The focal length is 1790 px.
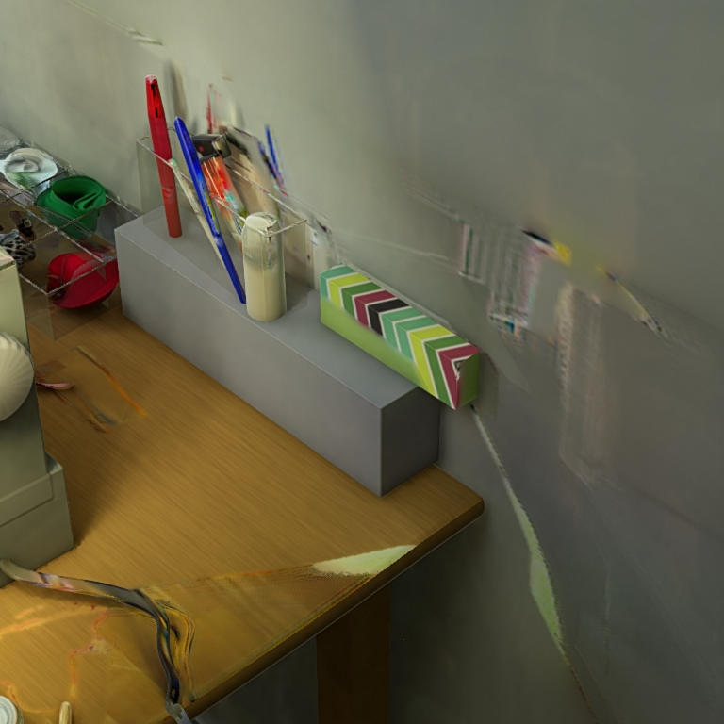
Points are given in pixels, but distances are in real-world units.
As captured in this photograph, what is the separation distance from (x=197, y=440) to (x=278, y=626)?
23.2 centimetres

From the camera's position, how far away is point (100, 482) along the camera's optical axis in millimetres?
1512

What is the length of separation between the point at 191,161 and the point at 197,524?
0.995 ft

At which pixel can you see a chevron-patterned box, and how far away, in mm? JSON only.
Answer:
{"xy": [432, 356], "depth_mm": 1424}

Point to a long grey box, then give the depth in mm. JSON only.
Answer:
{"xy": [392, 418], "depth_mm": 1452}

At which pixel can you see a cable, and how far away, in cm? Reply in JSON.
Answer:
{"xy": [106, 592], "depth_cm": 138.2}

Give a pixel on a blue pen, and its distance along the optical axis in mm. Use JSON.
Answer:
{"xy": [187, 141], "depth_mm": 1501}

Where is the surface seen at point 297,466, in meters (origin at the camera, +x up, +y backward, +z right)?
(-0.089, -1.527, -0.055)

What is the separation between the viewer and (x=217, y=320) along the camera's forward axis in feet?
5.143

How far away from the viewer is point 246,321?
5.023ft

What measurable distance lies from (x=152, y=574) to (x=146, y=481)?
111 millimetres

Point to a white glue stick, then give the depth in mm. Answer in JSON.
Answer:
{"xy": [248, 238], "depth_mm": 1481}

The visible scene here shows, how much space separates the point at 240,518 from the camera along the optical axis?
1.477 meters

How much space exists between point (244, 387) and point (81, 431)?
14.7 centimetres

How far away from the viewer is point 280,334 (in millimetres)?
1512

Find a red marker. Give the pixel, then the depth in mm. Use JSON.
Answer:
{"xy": [158, 119], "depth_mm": 1539}

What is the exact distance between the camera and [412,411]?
1468 mm

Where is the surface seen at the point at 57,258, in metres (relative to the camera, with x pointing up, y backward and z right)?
(0.098, -1.707, -0.289)

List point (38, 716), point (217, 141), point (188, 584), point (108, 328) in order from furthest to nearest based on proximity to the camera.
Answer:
point (108, 328)
point (217, 141)
point (188, 584)
point (38, 716)

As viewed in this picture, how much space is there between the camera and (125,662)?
1354 mm

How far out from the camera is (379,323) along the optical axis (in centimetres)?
145.9

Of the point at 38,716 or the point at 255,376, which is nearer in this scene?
the point at 38,716

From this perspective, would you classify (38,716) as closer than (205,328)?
Yes
